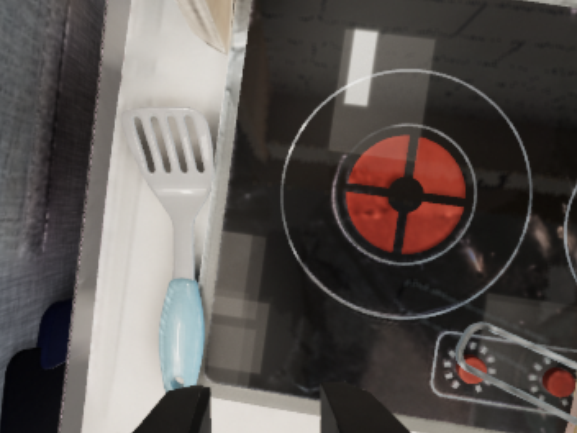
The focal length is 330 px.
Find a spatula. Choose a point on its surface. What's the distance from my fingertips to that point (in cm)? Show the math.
Where the fingertips would meet: pixel (272, 428), depth ≈ 8.5 cm
Spatula: pixel (189, 199), depth ≈ 14.9 cm
Forward = object depth - fingertip depth = 14.9 - 8.5 = 6.4 cm
Right of the fingertips ≈ -3.7 cm
Down from the fingertips ≈ -6.3 cm
Straight-line distance = √(forward² + right² + down²) = √(6.4² + (-3.7)² + (-6.3)²) = 9.7 cm
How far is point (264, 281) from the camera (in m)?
0.15
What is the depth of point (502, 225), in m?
0.14
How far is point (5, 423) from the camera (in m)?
0.21
